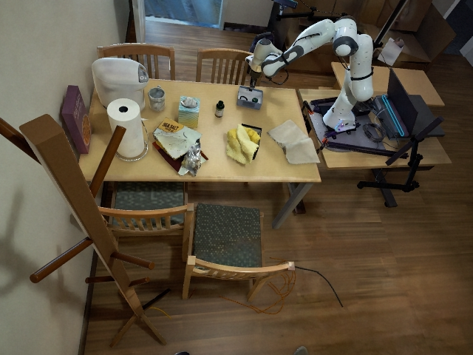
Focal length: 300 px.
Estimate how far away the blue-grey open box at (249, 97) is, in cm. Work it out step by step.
True span ~ 16.2 cm
Edges: (238, 95), (262, 100)
Span in the image = sqrt((262 - 238)**2 + (100 - 95)**2) = 25 px
Distance from the camera = focal length * true span / span in the image = 300 * 16.2 / 25 = 194.4 cm
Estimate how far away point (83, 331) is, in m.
1.73
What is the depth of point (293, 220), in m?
2.45
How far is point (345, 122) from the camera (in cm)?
194.8
